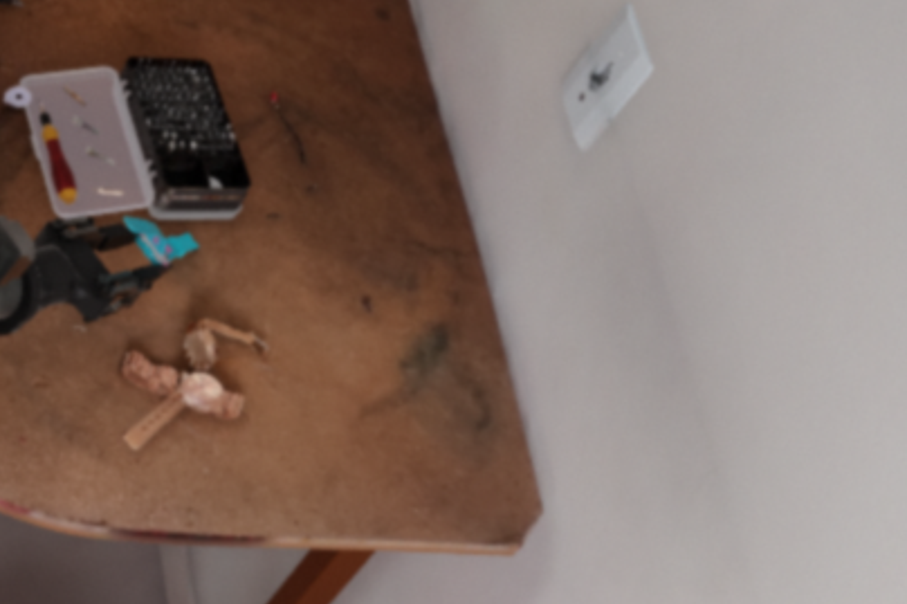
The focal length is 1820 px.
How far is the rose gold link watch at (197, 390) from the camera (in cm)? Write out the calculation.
Actual span ≈ 11.0 cm
Edges: (125, 360), (240, 408)
Apparent span = √((240 - 125)² + (408 - 360)²) = 125 px
Distance = focal length · actual span / apparent span = 1820 · 11.0 / 125 = 160.2 cm
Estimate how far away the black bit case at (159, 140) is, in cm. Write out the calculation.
Actual span ≈ 18.9 cm
Edges: (40, 162), (233, 128)
Apparent span = √((233 - 40)² + (162 - 128)²) = 196 px
Distance = focal length · actual span / apparent span = 1820 · 18.9 / 196 = 175.5 cm
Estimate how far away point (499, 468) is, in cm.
173.7
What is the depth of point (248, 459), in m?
1.62
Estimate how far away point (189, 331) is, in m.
1.65
